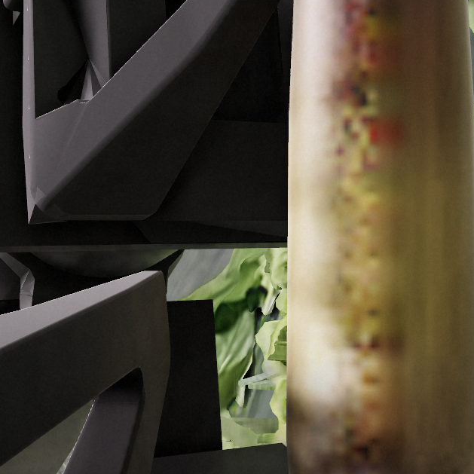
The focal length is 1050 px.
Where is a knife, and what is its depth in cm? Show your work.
Position in the image: (386, 210)
Endpoints: (291, 54), (470, 54)
Apparent size = 470 - 291 = 179 px
Physical size ≈ 2.4 cm
Depth = focal length * physical size / apparent size = 1050 * 2.4 / 179 = 14.1 cm
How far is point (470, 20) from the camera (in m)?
0.580
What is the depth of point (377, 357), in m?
0.128
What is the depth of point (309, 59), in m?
0.140
